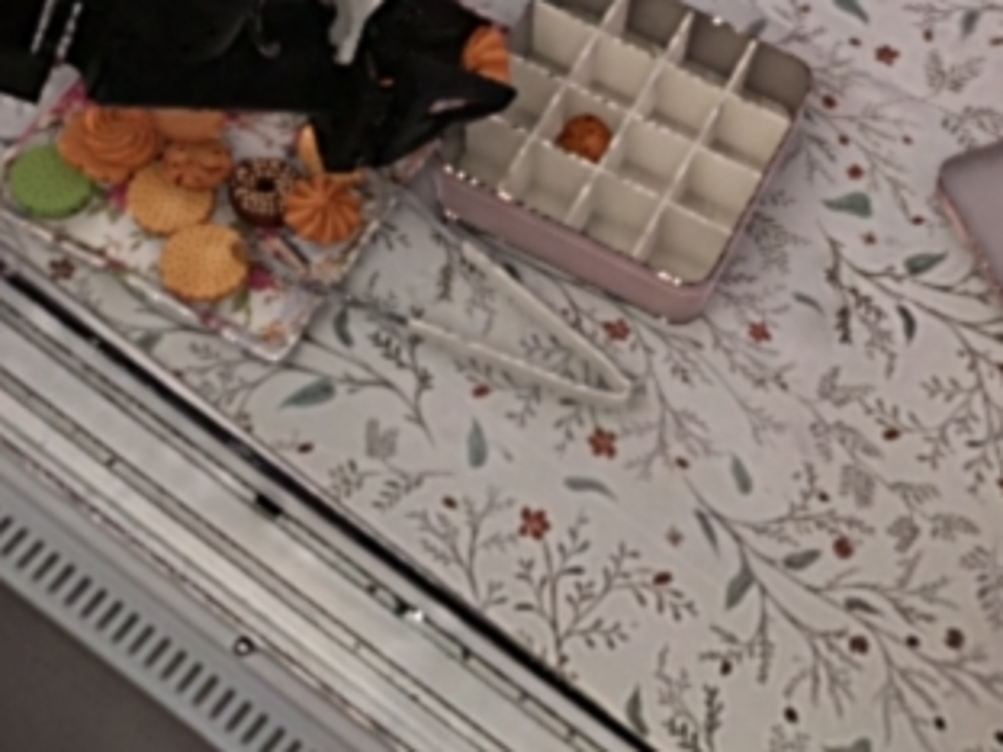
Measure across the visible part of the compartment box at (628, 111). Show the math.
True size ≈ 19.5 cm
Edge pixels: (553, 266), (682, 3)
Apparent size = √((682 − 553)² + (266 − 3)²) = 293 px
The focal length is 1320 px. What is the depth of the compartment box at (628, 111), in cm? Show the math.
Depth = focal length × true size / apparent size = 1320 × 19.5 / 293 = 87.8 cm
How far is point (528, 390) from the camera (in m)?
0.785
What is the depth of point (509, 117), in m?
0.853
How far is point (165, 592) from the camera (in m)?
0.706
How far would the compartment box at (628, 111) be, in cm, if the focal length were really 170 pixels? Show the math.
Depth = focal length × true size / apparent size = 170 × 19.5 / 293 = 11.3 cm
